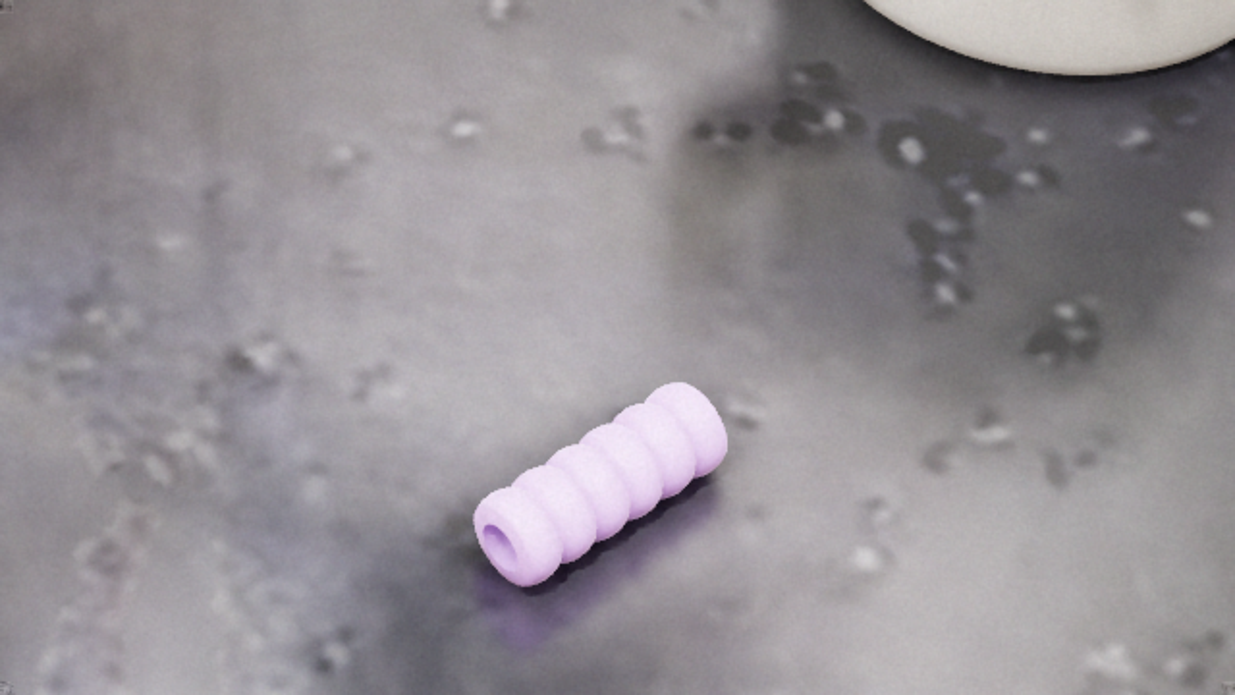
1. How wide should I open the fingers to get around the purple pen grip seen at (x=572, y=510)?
1.3 cm
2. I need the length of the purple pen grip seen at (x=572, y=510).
3.9 cm
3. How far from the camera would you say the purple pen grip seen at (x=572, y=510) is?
42.0 cm
